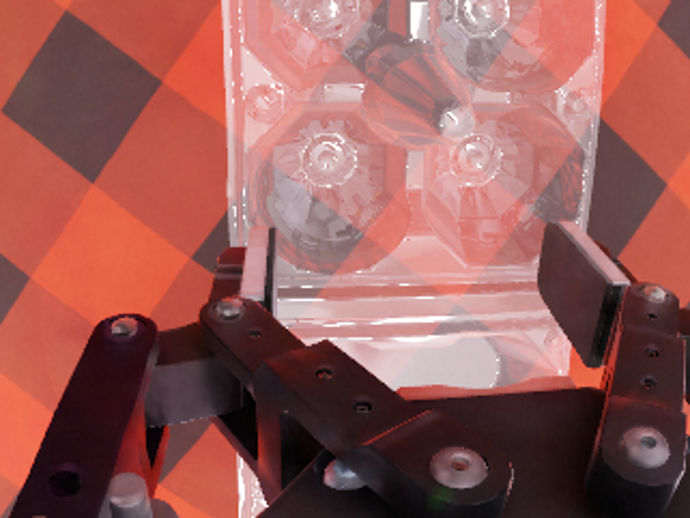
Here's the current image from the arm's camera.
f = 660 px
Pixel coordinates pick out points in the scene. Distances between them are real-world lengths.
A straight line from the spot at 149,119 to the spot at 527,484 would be 161 mm long.
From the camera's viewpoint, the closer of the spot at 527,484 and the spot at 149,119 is the spot at 527,484.
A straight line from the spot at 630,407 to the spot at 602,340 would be 57 mm long.
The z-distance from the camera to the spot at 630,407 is 86 mm.
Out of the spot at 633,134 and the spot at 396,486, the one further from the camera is the spot at 633,134.
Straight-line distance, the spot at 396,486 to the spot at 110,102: 162 mm.
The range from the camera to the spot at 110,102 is 194 mm.
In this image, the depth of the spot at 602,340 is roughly 140 mm.
